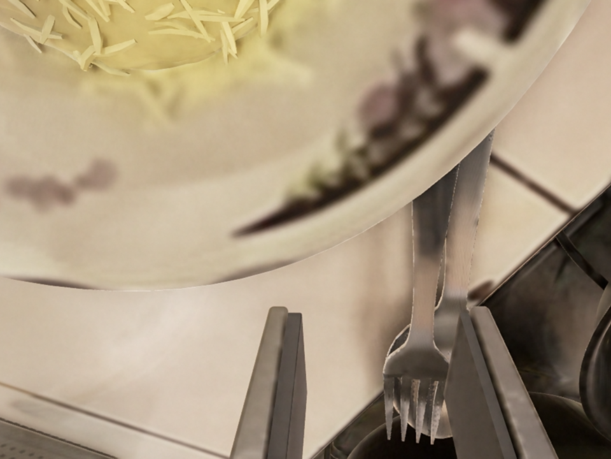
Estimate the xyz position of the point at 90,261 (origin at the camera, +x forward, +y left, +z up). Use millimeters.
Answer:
(126, 57, -8)

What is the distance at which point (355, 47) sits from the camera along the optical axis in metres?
0.102

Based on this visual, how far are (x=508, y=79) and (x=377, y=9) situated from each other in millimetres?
32

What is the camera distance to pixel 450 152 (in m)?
0.099

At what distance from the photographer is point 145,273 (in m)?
0.126

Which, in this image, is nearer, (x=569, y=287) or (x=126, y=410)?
(x=126, y=410)

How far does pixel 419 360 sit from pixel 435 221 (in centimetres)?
5.9

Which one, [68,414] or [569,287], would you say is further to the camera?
[569,287]

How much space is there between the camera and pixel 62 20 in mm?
110

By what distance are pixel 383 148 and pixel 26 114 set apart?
0.093 metres

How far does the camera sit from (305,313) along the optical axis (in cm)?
17.9

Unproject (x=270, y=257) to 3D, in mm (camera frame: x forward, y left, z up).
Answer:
(119, 9, -7)

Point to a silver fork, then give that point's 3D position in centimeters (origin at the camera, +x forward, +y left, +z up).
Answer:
[426, 211], at (12.9, -3.6, 0.5)

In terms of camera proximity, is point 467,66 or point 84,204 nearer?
point 467,66

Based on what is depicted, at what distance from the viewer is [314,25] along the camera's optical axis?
106mm

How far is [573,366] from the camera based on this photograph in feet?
1.103

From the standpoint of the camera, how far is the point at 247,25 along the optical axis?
11.1 cm

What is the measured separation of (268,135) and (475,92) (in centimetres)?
5.0
